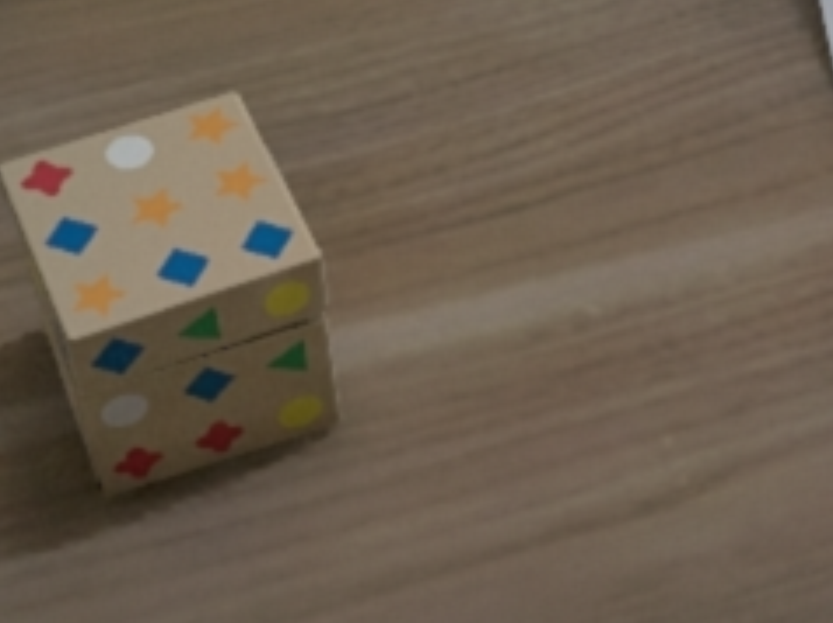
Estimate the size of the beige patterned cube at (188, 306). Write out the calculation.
Real span ~ 7.6 cm
Opposite edges: (129, 125), (236, 454)
Span in pixels = sqrt((236 - 129)**2 + (454 - 125)**2) = 346 px
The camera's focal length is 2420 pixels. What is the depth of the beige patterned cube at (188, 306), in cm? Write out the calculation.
Depth = focal length * real span / span in pixels = 2420 * 7.6 / 346 = 53.2 cm
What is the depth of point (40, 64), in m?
0.62
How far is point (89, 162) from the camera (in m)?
0.52
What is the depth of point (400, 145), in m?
0.60
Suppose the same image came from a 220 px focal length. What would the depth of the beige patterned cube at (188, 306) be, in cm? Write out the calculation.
Depth = focal length * real span / span in pixels = 220 * 7.6 / 346 = 4.8 cm
